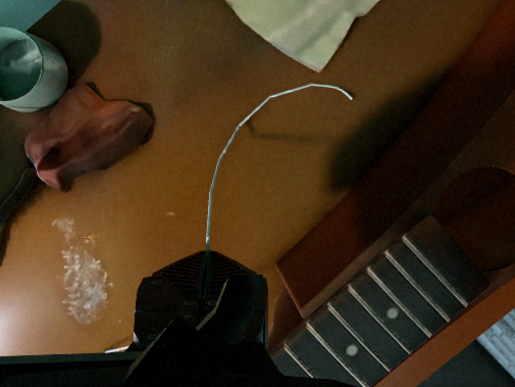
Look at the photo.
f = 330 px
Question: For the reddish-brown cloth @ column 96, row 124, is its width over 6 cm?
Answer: yep

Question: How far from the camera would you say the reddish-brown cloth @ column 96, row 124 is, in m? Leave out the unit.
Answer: 0.271

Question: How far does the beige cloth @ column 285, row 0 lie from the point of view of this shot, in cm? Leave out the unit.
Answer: 26.6

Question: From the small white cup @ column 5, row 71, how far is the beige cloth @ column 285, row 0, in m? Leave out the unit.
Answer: 0.235

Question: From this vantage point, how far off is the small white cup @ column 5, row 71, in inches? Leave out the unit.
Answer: 10.6

